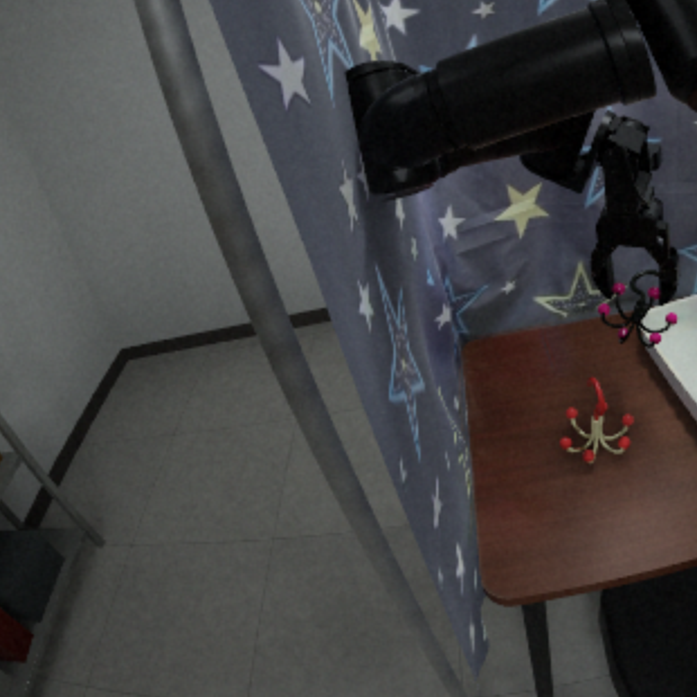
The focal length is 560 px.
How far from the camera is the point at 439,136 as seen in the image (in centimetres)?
43.4

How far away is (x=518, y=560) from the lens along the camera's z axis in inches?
28.95

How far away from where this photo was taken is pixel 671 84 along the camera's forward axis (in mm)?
341

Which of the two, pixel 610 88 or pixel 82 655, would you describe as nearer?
pixel 610 88

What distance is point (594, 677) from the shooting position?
44.94 inches

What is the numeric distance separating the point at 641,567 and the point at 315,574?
120.5cm

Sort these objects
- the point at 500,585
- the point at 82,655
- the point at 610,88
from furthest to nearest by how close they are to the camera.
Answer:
the point at 82,655 → the point at 500,585 → the point at 610,88

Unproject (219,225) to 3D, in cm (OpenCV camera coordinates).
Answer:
(-7.5, -6.9, 31.1)

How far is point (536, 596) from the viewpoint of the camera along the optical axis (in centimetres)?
68.7

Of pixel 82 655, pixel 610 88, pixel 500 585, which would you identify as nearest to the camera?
pixel 610 88

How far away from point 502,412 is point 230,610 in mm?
1179

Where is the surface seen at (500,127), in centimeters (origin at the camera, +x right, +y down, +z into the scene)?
(11.9, -17.8, 41.3)

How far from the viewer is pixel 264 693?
54.27 inches

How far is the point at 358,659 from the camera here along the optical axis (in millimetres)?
1397

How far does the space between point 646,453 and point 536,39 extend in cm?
68.4

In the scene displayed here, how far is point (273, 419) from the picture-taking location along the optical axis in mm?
2348

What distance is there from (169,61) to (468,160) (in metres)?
0.394

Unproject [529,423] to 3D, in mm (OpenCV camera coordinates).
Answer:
(312, 135, 937)

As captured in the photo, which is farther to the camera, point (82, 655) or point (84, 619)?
point (84, 619)

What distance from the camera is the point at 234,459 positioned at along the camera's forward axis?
2209 mm

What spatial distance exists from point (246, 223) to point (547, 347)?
35.26 inches

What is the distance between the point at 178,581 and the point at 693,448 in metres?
1.656
